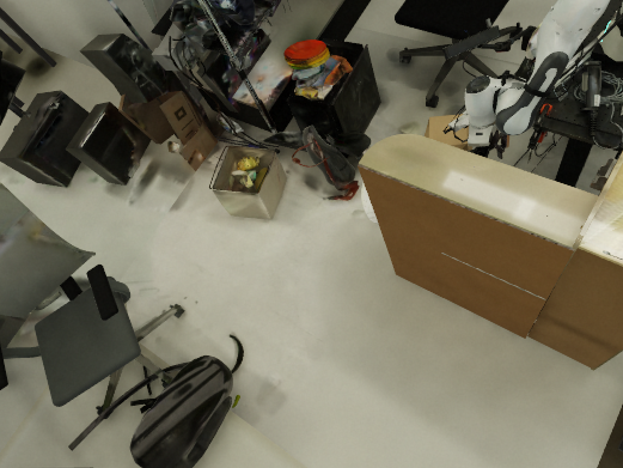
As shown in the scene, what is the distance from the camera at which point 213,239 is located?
2717mm

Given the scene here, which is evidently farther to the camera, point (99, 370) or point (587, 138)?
point (99, 370)

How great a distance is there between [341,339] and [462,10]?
64.08 inches

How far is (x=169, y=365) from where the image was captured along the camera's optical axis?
8.095 feet

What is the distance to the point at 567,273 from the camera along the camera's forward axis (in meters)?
1.36

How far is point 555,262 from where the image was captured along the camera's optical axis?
1331 mm

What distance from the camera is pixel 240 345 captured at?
2392 millimetres

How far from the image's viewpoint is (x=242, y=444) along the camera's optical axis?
220.3cm

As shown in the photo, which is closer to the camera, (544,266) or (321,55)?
(544,266)

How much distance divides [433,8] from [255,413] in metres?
2.09

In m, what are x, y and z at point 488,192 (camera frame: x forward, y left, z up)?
(1.340, -0.481, 0.113)

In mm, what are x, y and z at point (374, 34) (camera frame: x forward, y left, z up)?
(3021, -386, 1223)

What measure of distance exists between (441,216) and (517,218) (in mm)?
237

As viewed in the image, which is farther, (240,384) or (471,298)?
(240,384)

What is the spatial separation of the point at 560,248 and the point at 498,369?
98.1 cm

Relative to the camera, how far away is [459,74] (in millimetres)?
2728

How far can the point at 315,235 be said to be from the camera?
8.384 feet
